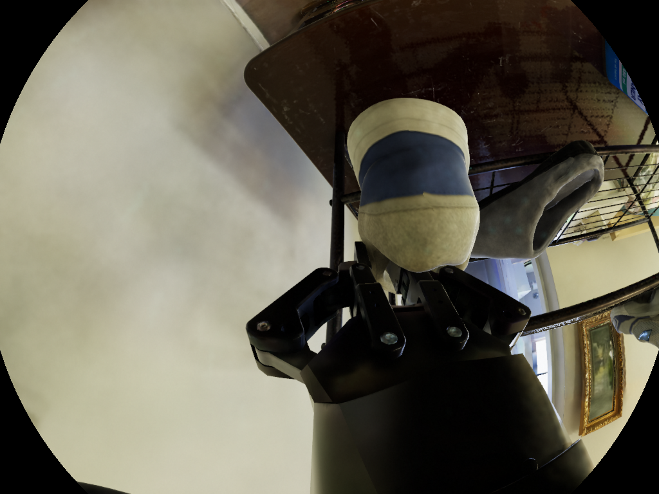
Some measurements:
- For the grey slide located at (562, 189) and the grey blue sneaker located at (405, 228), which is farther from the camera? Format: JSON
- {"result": "grey slide"}
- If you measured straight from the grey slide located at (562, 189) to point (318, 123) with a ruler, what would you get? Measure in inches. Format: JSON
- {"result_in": 14}
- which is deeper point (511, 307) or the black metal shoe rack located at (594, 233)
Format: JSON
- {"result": "black metal shoe rack located at (594, 233)"}
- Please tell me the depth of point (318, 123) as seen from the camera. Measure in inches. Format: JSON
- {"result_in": 13}
